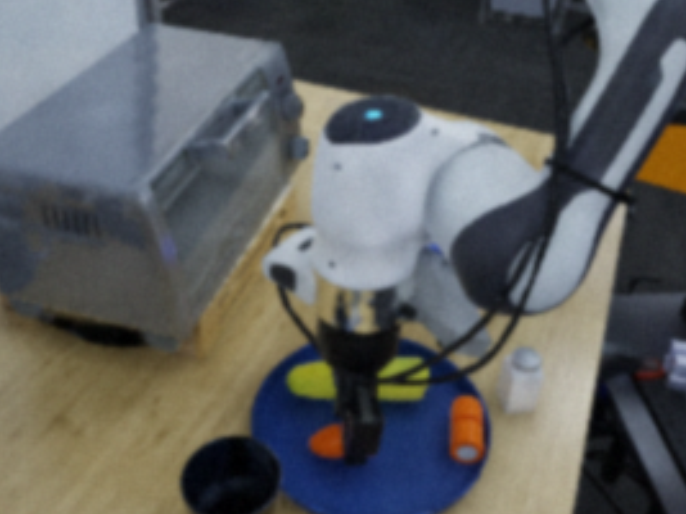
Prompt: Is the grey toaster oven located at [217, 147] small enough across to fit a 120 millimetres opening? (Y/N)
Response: N

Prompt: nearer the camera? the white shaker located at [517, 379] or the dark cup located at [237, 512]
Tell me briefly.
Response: Should be the dark cup.

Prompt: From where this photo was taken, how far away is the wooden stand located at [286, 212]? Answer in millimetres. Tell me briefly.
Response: Depth: 1043 millimetres.

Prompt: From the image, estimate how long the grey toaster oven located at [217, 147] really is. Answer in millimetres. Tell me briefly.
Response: I'd guess 428 millimetres.

